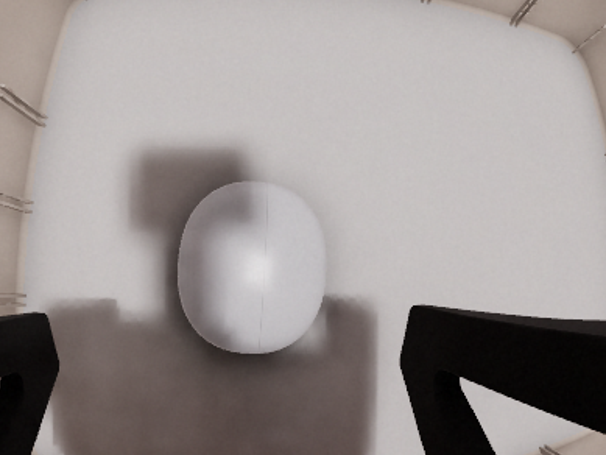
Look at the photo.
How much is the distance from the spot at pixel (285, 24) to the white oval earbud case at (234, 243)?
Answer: roughly 10.5 cm
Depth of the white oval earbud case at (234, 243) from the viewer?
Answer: Around 10.8 cm.
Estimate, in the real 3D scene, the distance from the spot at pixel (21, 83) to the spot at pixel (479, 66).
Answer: Looks like 20.9 cm.
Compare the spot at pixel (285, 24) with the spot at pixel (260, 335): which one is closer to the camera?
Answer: The spot at pixel (260, 335) is closer.
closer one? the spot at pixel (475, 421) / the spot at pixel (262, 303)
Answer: It's the spot at pixel (475, 421).
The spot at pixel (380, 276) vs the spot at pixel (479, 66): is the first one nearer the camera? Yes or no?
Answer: yes
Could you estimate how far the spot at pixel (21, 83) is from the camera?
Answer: Roughly 10.7 cm.
